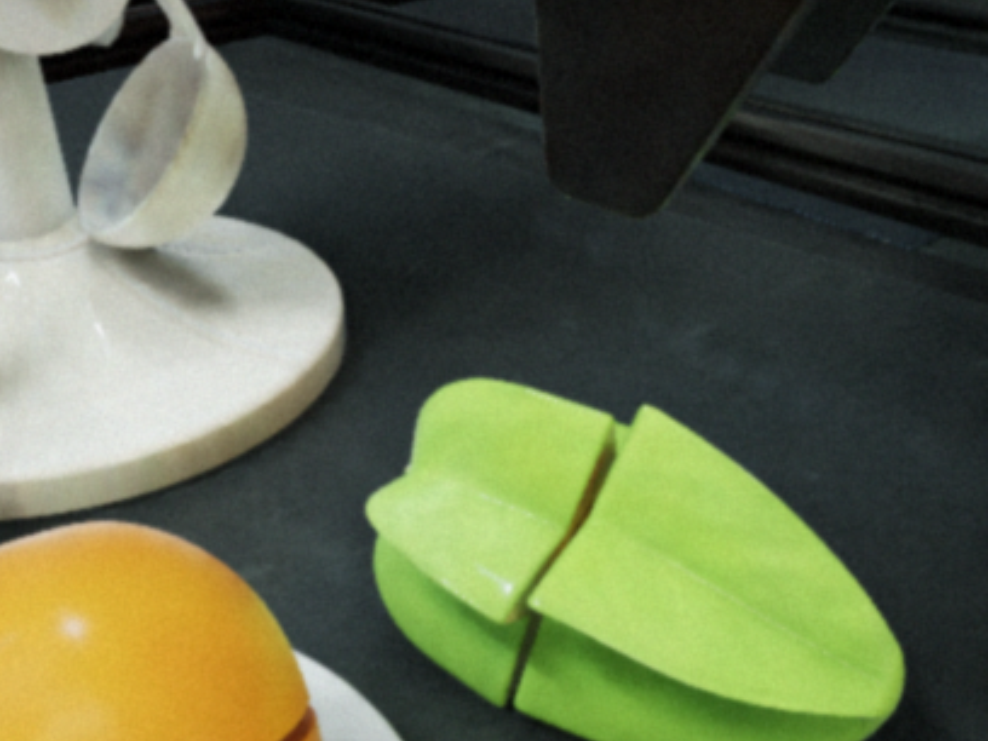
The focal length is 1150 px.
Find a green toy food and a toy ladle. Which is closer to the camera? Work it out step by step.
Green toy food: at (749, 630), depth ≈ 15.0 cm
Toy ladle: at (151, 134), depth ≈ 27.2 cm
Compare the depths: 15.0 < 27.2
Answer: green toy food
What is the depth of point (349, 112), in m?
0.438
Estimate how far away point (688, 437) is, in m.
0.153
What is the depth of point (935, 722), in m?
0.170
